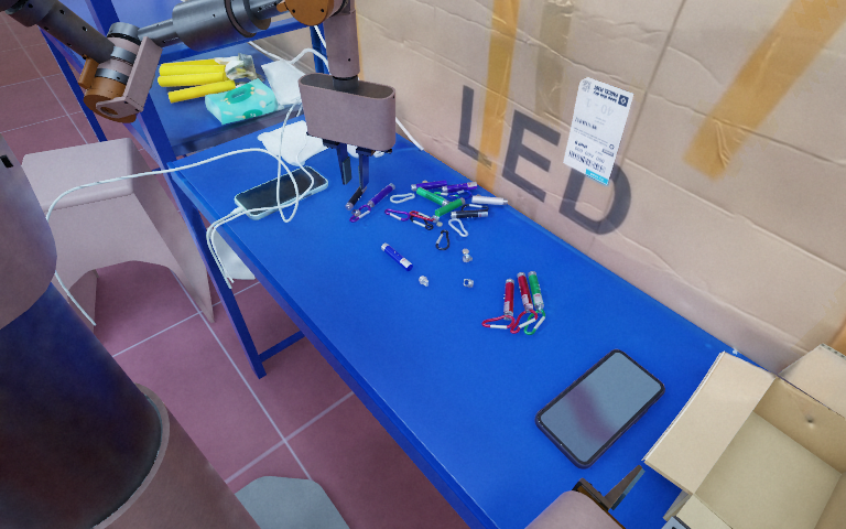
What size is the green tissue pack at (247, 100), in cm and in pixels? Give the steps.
Actual span ≈ 13.5 cm
Opposite edges: (211, 112), (273, 92)
Apparent span = √((273 − 211)² + (112 − 92)²) = 65 px
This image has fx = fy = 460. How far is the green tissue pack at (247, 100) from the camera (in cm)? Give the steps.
Distance = focal length × actual span / apparent span = 460 × 13.5 / 65 = 95.5 cm
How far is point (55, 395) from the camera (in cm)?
34.4
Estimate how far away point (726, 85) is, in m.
0.47
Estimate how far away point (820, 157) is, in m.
0.44
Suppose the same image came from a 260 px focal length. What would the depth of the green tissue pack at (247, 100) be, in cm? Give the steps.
Distance = focal length × actual span / apparent span = 260 × 13.5 / 65 = 54.0 cm
